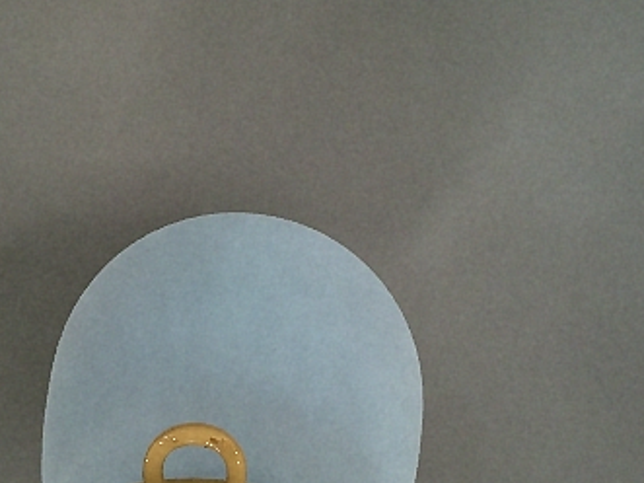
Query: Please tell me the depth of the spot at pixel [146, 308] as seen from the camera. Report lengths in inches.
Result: 9.1 in
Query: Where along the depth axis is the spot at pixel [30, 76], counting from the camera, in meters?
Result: 0.329 m
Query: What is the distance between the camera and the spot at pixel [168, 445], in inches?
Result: 5.8 in
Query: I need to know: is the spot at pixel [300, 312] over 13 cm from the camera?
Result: yep
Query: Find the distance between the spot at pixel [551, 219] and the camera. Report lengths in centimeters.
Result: 33.4 cm
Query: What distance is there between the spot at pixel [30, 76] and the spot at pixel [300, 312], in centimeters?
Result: 12.7 cm
